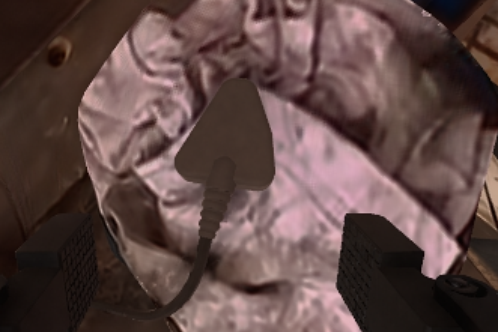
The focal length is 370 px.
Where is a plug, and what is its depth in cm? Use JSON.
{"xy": [217, 141], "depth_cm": 12.8}
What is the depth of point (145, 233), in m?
0.16
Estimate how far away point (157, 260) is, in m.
0.16
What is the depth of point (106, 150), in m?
0.16
